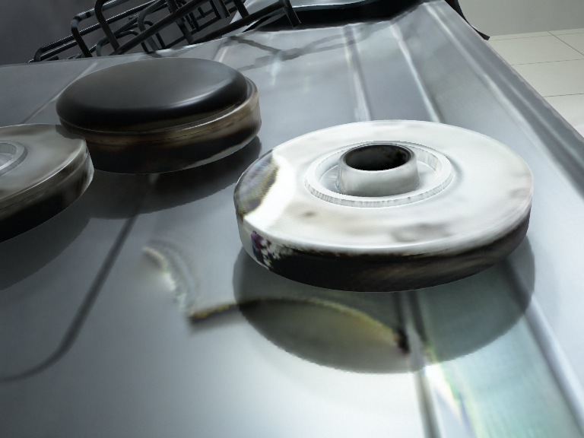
Query: Checking: how far is the black wire pan support @ (x=290, y=10) from my camera right now?
A. 31 cm
B. 22 cm
Result: A
Query: Checking: how far is the spot at (x=340, y=93) from my camera right now?
A. 247 cm
B. 53 cm
C. 114 cm
D. 25 cm
Result: D
Query: Checking: how far is the black wire pan supports @ (x=103, y=6) from my camera right now?
A. 81 cm
B. 41 cm
C. 21 cm
Result: B
Query: Checking: how far is the small black burner cap @ (x=170, y=87) from my camera right now?
A. 11 cm
B. 7 cm
C. 4 cm
D. 19 cm
Result: D
Query: Checking: how far is the spot at (x=289, y=225) from my camera right now?
A. 12 cm
B. 20 cm
Result: A
